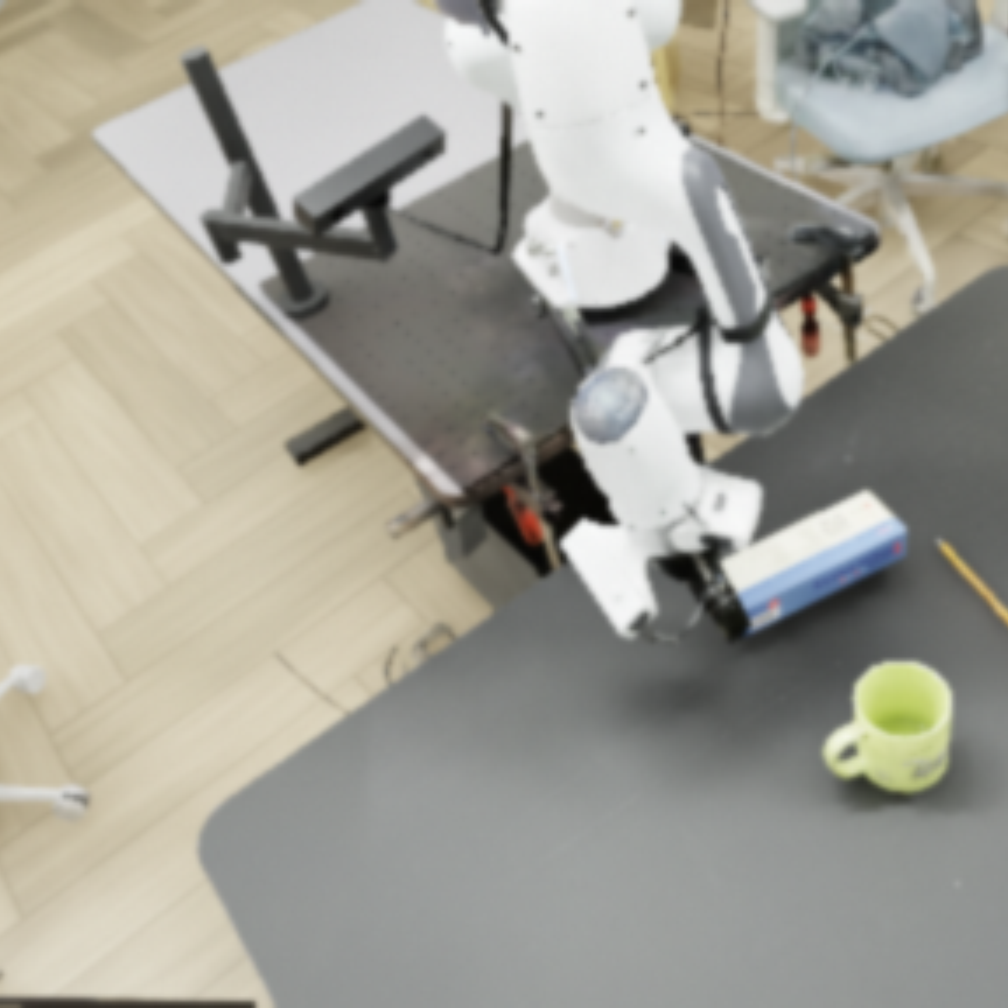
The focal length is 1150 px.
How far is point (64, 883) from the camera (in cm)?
213.4
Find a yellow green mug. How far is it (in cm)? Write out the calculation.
Location: (908, 729)
Endpoints: (879, 783), (911, 661)
Size in pixels = sqrt((911 - 879)**2 + (783 - 661)**2) = 126 px
True size ~ 11.9 cm
Depth = focal length * true size / size in pixels = 1150 * 11.9 / 126 = 108.6 cm
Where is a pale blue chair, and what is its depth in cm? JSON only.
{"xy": [852, 124], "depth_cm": 240.3}
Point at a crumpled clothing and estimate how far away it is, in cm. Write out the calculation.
Location: (911, 26)
Endpoints: (805, 64), (982, 23)
Size in pixels = sqrt((982 - 805)**2 + (64 - 23)**2) = 182 px
True size ~ 37.0 cm
Depth = focal length * true size / size in pixels = 1150 * 37.0 / 182 = 233.8 cm
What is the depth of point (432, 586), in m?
2.45
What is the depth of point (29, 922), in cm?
209.3
